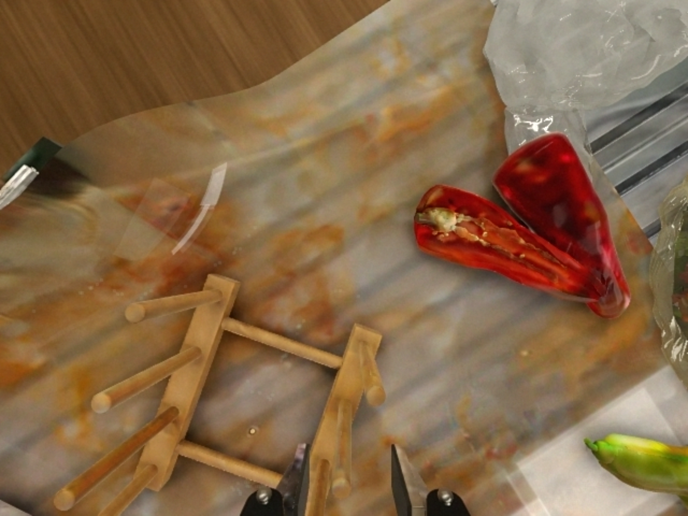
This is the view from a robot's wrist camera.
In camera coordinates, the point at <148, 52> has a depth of 40 in.
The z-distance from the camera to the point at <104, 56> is 40 in.
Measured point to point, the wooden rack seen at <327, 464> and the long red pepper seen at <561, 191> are 10 in apart.
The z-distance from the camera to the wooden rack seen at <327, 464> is 9 in.
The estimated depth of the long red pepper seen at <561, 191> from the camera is 8 in.
